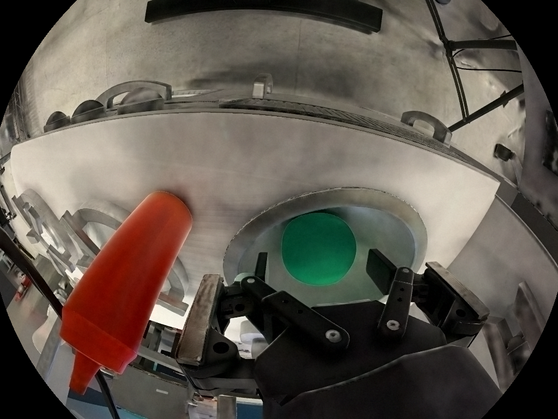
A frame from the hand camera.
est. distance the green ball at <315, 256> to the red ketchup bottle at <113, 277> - 0.126 meters
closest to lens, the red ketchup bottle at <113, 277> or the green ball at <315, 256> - the red ketchup bottle
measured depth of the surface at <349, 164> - 0.092 meters
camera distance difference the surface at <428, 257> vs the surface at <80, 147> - 0.050 meters
